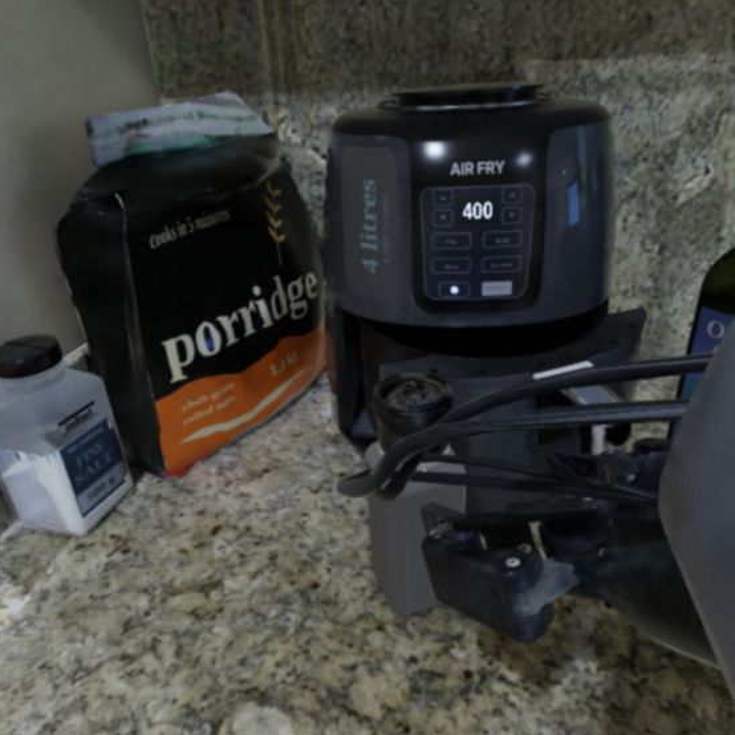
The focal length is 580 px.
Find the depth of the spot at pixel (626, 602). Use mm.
203 millimetres
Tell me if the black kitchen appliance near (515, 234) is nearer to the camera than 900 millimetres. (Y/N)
Y
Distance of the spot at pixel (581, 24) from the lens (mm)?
586 millimetres
